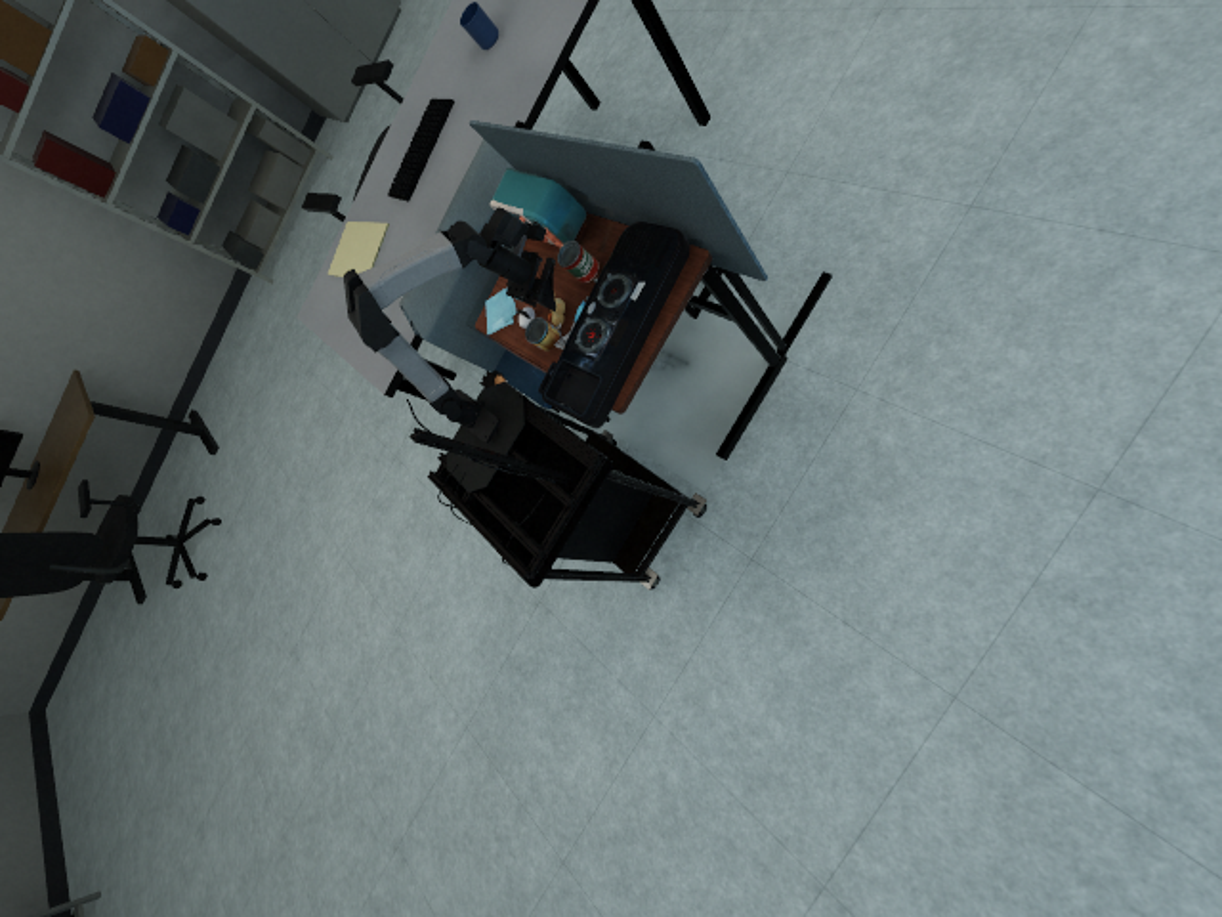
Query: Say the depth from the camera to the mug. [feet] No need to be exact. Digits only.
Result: 5
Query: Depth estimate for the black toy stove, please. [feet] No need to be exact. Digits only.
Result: 4
